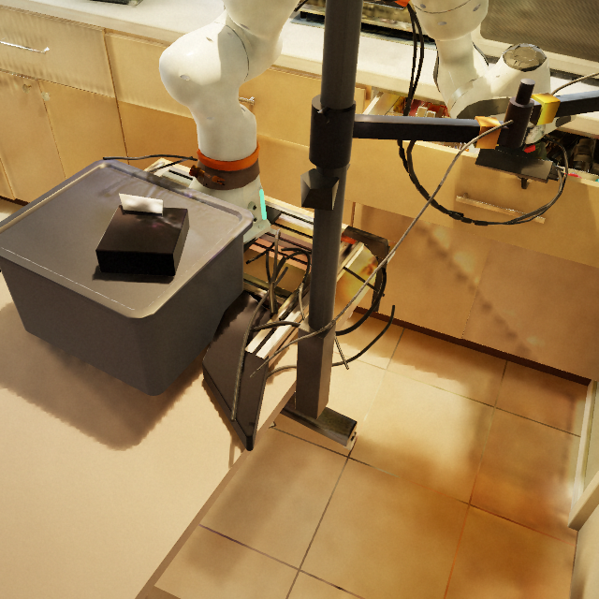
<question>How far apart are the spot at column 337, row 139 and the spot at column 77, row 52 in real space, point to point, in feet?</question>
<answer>4.9</answer>
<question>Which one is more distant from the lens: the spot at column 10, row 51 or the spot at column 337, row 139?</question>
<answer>spot at column 10, row 51</answer>
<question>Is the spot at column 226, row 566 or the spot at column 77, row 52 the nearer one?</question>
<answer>spot at column 226, row 566</answer>
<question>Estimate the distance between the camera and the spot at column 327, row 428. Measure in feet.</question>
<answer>5.8</answer>
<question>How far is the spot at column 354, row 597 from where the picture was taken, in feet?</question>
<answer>5.1</answer>
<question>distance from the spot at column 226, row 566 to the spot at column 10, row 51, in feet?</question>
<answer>5.5</answer>
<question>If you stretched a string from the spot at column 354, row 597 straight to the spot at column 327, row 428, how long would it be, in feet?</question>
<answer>1.4</answer>
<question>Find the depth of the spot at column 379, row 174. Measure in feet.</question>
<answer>4.9</answer>
